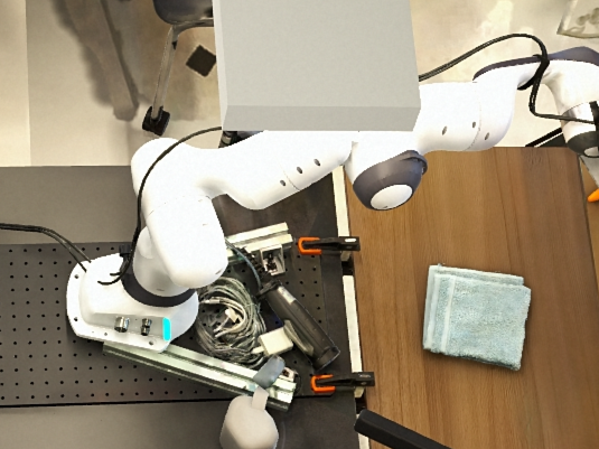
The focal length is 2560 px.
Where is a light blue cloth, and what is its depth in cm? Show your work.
Position in the image: (493, 333)
Endpoints: (425, 309), (525, 324)
Apparent span = √((525 - 425)² + (324 - 309)²) = 101 px
Physical span ≈ 17.7 cm
Distance = focal length · physical span / apparent span = 2560 · 17.7 / 101 = 448.6 cm
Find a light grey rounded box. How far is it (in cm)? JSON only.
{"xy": [254, 429], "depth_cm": 423.1}
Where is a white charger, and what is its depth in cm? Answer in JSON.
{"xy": [271, 343], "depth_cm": 438.6}
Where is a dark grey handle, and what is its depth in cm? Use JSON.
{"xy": [305, 339], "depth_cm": 437.5}
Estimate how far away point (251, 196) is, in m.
4.001
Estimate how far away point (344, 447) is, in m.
4.350
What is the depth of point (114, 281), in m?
4.229
